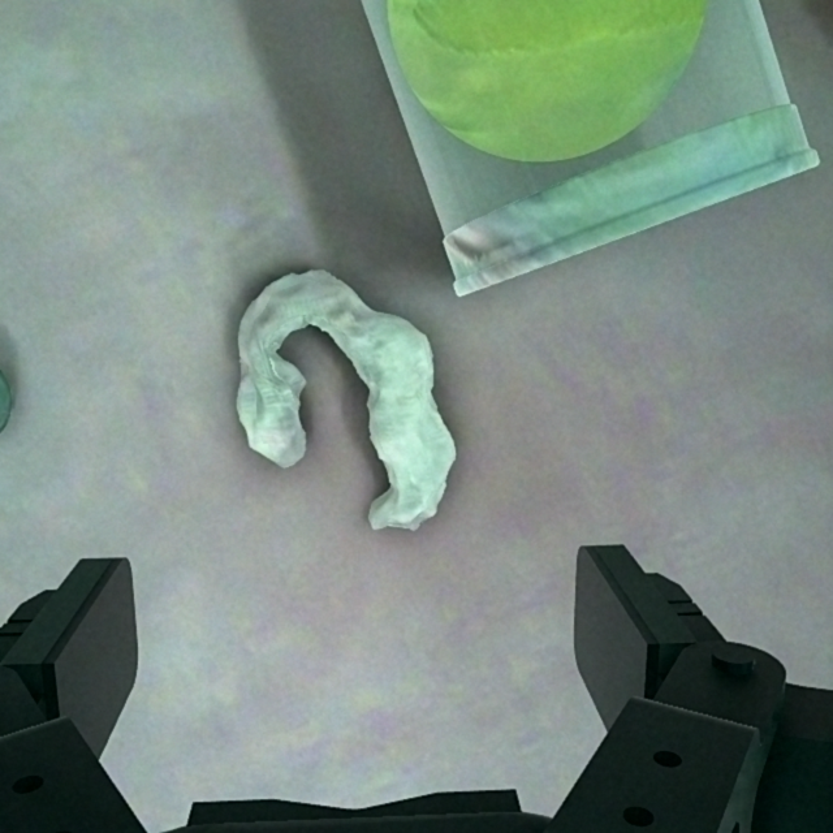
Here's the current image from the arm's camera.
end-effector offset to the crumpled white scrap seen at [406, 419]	1.1 centimeters to the right / 1.5 centimeters up / 6.6 centimeters forward
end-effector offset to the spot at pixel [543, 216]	3.3 centimeters to the right / 6.2 centimeters up / 2.2 centimeters forward
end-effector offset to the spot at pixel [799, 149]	8.1 centimeters to the right / 7.4 centimeters up / 2.7 centimeters forward
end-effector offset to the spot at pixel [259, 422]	2.3 centimeters to the left / 1.3 centimeters up / 7.3 centimeters forward
